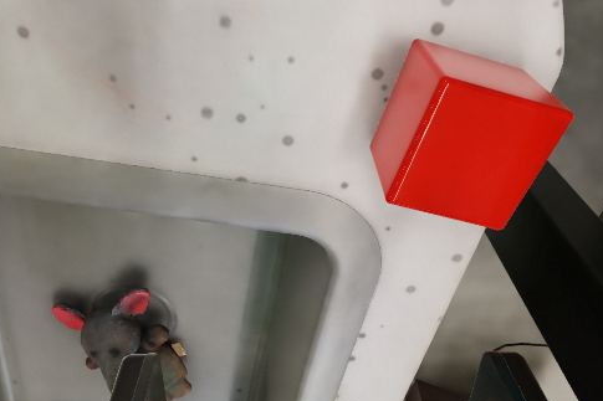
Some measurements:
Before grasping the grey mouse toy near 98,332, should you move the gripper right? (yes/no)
No

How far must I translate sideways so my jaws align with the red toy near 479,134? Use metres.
0.033 m to the right

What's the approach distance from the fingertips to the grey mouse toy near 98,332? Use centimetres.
11.3 cm

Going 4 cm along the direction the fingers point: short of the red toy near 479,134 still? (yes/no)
No

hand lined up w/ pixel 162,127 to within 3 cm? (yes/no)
No

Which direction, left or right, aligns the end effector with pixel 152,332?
Left

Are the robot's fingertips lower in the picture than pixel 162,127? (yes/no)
Yes

